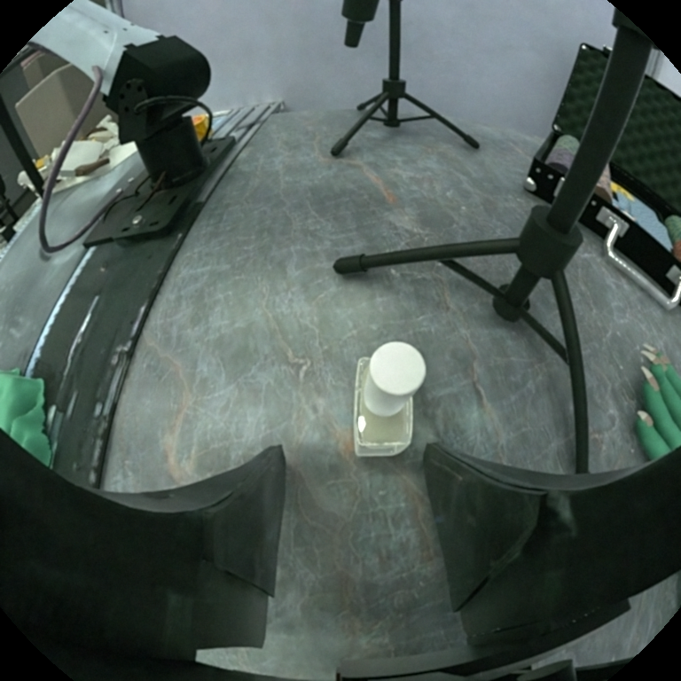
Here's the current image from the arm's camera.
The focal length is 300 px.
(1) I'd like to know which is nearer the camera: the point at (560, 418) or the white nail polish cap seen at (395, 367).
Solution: white nail polish cap seen at (395, 367)
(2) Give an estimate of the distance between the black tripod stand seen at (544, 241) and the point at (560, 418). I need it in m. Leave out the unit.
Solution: 0.10
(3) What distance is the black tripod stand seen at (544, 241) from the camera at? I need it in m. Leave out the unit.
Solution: 0.10
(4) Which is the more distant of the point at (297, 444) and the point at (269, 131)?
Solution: point at (269, 131)
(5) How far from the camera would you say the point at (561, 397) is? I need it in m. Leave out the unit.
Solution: 0.13
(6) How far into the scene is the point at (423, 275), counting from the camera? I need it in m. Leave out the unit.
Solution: 0.18
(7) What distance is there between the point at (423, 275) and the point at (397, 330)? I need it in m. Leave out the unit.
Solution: 0.05
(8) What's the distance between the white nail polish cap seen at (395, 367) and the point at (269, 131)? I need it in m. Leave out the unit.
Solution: 0.40
